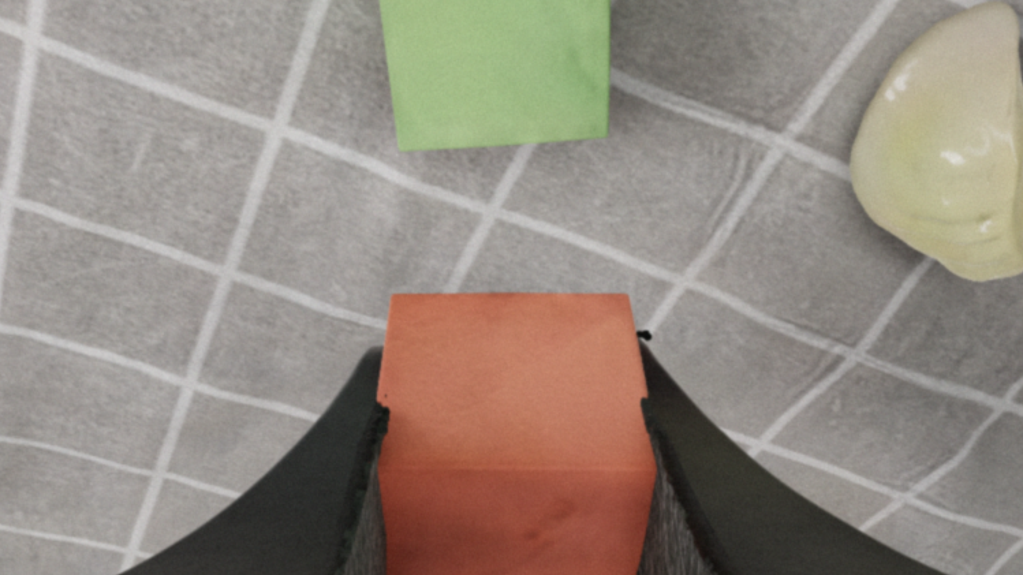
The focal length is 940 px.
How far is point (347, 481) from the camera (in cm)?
10.3
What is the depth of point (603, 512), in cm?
11.8
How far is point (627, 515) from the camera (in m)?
0.118
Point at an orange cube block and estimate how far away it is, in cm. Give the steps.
Position in the image: (521, 419)
Endpoints: (378, 461), (654, 456)
Apparent size = √((654 - 378)² + (461 - 456)²) = 276 px
Actual size ≈ 3.3 cm
Depth = focal length · actual size / apparent size = 940 · 3.3 / 276 = 11.2 cm
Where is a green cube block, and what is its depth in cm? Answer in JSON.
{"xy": [485, 63], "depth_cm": 14.6}
